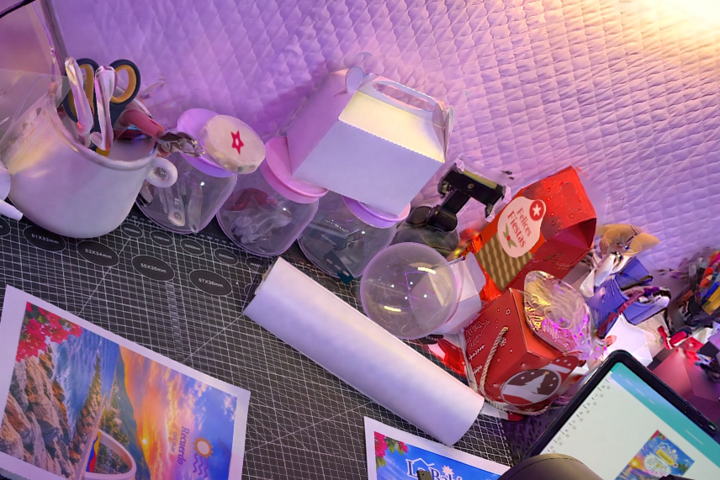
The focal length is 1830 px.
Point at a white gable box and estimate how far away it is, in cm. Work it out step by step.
Pixel: (373, 126)
Opposite edges: (300, 110), (439, 168)
Size in pixels = sqrt((439 - 300)^2 + (168 - 110)^2) = 151 px
True size ≈ 17.9 cm
Depth = focal length * true size / size in pixels = 1830 * 17.9 / 151 = 216.9 cm
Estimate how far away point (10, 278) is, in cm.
194.1
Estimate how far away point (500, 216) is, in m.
2.367
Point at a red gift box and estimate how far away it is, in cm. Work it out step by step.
Pixel: (505, 378)
Opposite edges: (477, 317), (554, 400)
Size in pixels = sqrt((554 - 477)^2 + (400 - 317)^2) = 113 px
True size ≈ 14.0 cm
Depth = focal length * true size / size in pixels = 1830 * 14.0 / 113 = 226.7 cm
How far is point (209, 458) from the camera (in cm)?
190.7
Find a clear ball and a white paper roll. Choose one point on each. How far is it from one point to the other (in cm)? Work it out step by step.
Clear ball: at (412, 299), depth ≈ 216.8 cm
White paper roll: at (397, 372), depth ≈ 214.1 cm
Gap in the image plane ≈ 8.6 cm
Depth gap = 216.8 - 214.1 = 2.7 cm
Distance = sqrt(gap in the image plane^2 + depth gap^2) = sqrt(8.6^2 + 2.7^2) = 9.0 cm
